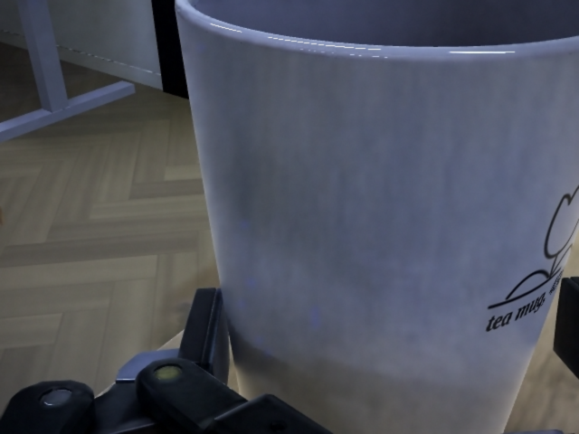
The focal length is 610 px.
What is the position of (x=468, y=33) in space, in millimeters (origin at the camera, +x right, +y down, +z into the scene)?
(44, -45, 150)

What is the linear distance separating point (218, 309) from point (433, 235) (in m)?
0.062

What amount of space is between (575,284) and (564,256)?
1.56 inches

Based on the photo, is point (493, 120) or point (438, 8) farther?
point (438, 8)

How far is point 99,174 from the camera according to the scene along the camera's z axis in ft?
5.894

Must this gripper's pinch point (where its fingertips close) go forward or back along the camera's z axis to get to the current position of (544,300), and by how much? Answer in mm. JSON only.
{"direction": "back", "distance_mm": 52}

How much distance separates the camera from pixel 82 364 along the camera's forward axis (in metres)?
1.143

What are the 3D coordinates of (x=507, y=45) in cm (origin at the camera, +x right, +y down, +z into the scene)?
(2.9, -2.3, 8.1)

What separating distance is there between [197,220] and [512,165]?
4.939 ft

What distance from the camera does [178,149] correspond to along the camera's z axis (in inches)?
76.02

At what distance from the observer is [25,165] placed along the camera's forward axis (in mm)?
1848

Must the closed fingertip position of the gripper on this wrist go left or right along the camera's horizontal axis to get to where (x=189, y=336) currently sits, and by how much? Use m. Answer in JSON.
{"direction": "left", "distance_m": 0.047}

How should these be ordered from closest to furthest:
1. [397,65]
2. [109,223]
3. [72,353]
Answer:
[397,65] < [72,353] < [109,223]

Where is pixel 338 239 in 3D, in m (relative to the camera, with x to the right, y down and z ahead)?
(0.008, 0.004, 0.099)

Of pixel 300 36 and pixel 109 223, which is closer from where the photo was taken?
pixel 300 36

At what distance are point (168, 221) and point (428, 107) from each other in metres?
1.519

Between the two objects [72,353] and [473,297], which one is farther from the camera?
[72,353]

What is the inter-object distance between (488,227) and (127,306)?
4.124ft

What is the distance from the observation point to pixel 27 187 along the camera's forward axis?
1.732 m

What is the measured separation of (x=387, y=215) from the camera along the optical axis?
9.4 centimetres

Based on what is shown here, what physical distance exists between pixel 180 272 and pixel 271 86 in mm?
1323

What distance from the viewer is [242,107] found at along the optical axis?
3.77 inches

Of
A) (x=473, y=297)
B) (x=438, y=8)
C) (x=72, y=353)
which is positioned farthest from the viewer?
(x=72, y=353)

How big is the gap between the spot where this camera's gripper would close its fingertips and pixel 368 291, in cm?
6.8

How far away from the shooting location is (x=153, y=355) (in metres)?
0.128

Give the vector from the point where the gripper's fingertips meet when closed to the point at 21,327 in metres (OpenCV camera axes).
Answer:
(-0.565, 0.201, 1.062)

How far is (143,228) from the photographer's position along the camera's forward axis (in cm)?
154.2
